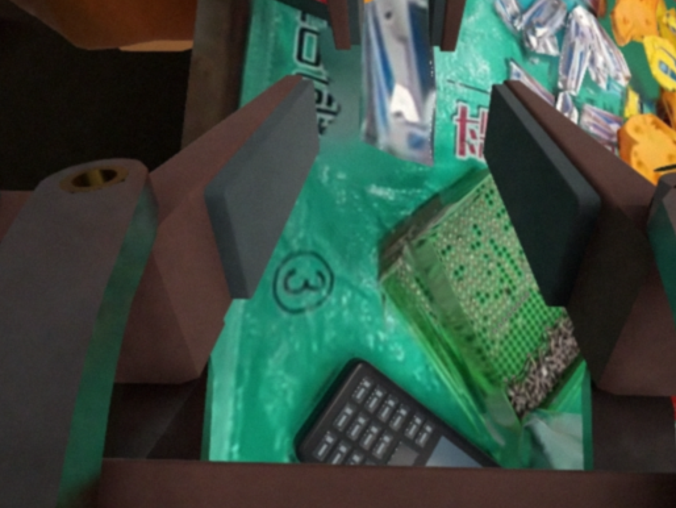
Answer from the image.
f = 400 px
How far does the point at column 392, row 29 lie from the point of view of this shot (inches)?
4.5 inches
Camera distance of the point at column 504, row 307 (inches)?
9.0 inches
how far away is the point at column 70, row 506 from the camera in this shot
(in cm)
2.1 centimetres
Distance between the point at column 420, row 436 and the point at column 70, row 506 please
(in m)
0.220 metres
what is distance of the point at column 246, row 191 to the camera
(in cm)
6.1 centimetres
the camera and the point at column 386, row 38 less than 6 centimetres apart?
No
